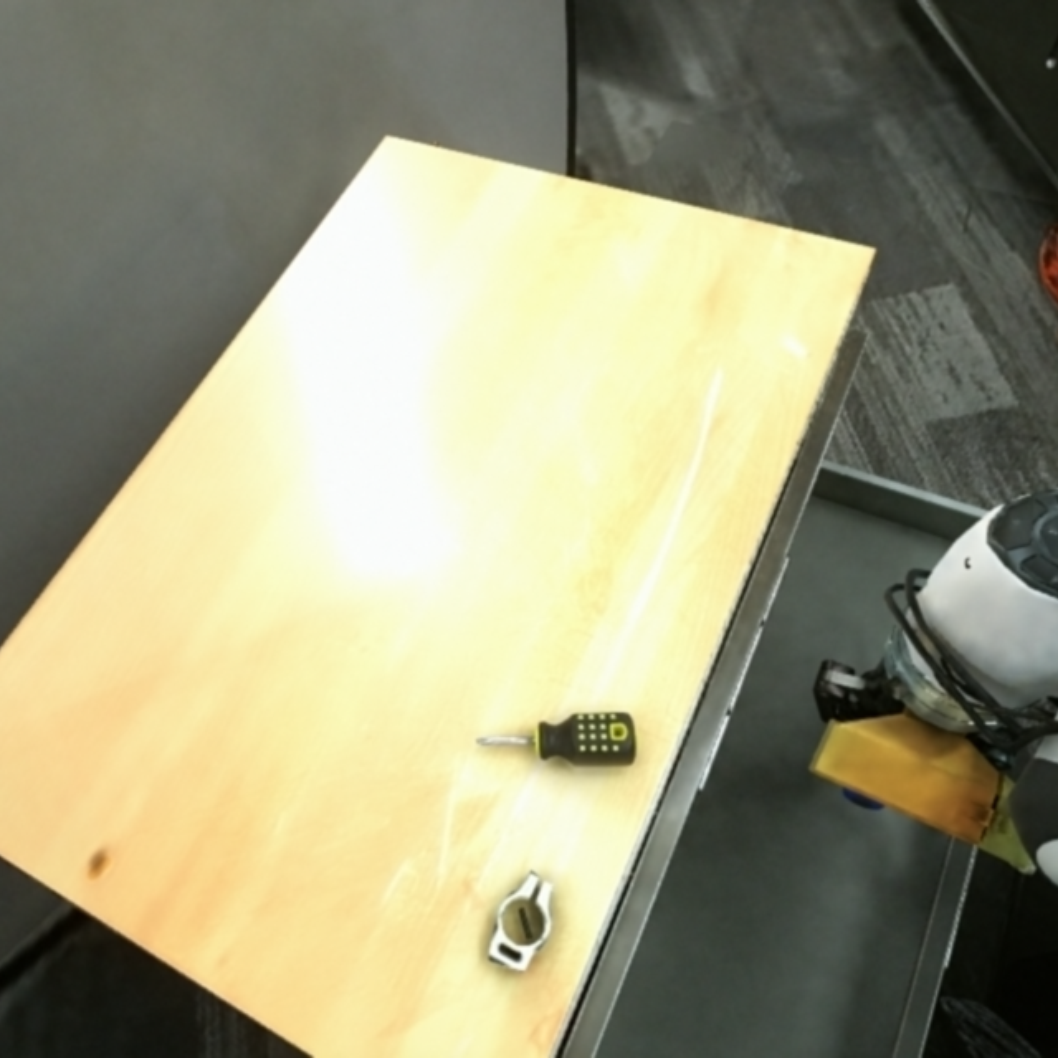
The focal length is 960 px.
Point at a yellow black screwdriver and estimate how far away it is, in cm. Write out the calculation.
Location: (602, 739)
Opposite edges: (476, 739), (638, 739)
Apparent span = 638 - 476 = 162 px
Real span ≈ 9.8 cm
Distance = focal length * real span / apparent span = 960 * 9.8 / 162 = 58.1 cm
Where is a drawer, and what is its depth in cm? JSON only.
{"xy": [721, 676], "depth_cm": 67.5}
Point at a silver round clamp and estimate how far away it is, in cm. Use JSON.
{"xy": [509, 962], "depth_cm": 53.2}
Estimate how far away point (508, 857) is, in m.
0.58
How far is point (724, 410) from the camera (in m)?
0.71
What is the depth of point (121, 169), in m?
0.98
